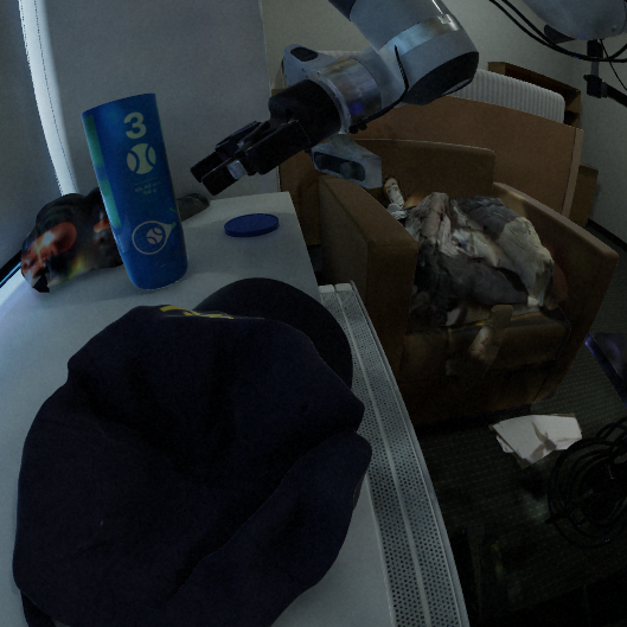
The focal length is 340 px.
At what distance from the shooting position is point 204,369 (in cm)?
15.4

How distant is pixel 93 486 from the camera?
11.3cm

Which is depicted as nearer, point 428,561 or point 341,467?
point 341,467

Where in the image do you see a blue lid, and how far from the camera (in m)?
(232, 226), 0.464 m

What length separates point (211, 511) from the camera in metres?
0.145

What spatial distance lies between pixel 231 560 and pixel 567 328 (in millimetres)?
1080

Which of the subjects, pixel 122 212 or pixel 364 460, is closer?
pixel 364 460

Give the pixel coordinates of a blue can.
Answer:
(152, 203)

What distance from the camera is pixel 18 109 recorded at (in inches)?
13.71

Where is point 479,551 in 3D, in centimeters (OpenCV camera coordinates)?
(45.4, 59.2, 66.3)

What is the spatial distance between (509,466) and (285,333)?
1149 mm

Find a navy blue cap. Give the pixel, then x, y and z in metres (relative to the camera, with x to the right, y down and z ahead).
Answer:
(136, 461), at (-0.092, 0.077, 0.151)

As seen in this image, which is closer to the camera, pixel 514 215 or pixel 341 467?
pixel 341 467

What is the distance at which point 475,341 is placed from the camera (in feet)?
2.097

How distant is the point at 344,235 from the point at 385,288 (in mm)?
224

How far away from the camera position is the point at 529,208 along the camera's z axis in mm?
987

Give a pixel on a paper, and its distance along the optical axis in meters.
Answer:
(518, 439), 1.020 meters

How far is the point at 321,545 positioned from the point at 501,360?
0.916 m

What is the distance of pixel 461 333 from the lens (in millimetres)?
801

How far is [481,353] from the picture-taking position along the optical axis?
645mm

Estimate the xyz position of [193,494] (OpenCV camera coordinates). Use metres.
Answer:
(-0.063, 0.096, 0.156)
